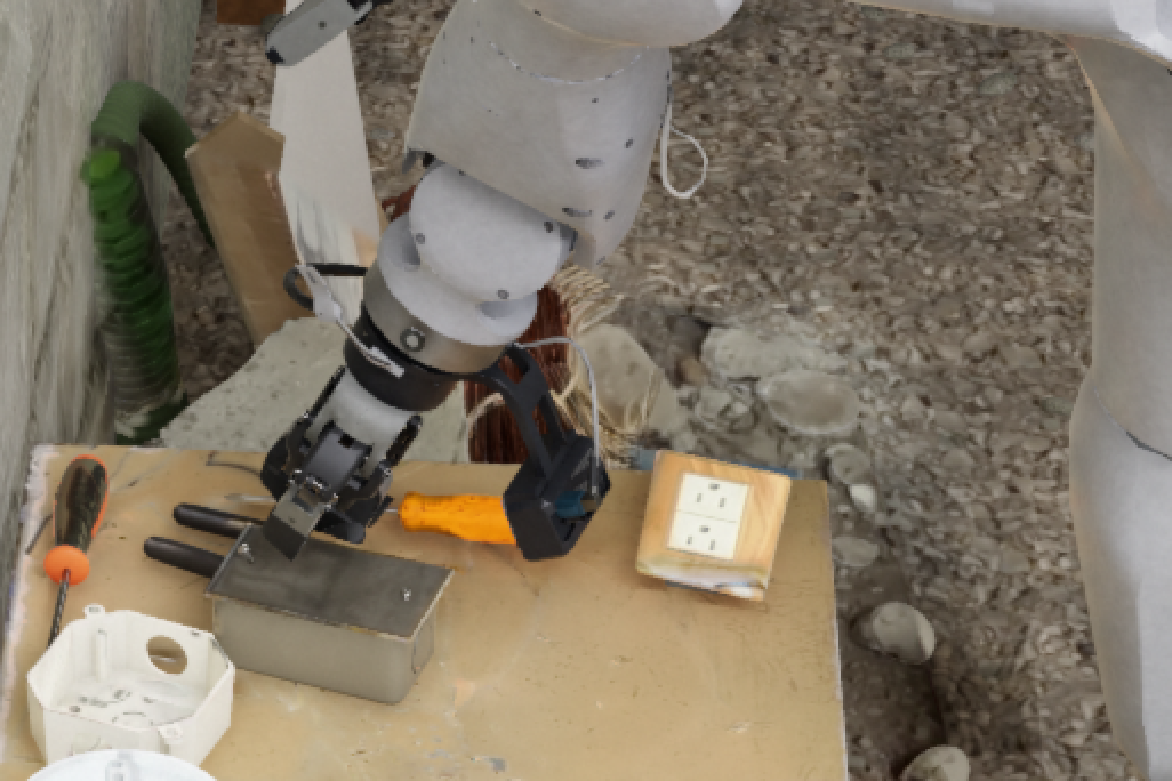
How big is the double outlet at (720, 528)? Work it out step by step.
True size ≈ 7.0 cm
Edges: (644, 512), (778, 541)
Apparent size = √((778 - 644)² + (541 - 512)²) = 137 px
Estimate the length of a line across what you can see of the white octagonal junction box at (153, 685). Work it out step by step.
True size ≈ 10.0 cm
Edges: (27, 684), (232, 687)
Apparent size = √((232 - 27)² + (687 - 684)²) = 205 px
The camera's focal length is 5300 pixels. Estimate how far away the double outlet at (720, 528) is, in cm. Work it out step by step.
Distance = focal length × true size / apparent size = 5300 × 7.0 / 137 = 270.8 cm
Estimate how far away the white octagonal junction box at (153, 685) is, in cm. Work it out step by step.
Distance = focal length × true size / apparent size = 5300 × 10.0 / 205 = 258.5 cm
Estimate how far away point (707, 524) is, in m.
2.709
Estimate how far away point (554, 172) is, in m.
2.339
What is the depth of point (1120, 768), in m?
3.780
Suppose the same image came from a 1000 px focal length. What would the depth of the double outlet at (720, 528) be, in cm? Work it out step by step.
Distance = focal length × true size / apparent size = 1000 × 7.0 / 137 = 51.1 cm
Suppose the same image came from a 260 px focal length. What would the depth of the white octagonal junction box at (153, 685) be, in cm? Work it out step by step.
Distance = focal length × true size / apparent size = 260 × 10.0 / 205 = 12.7 cm
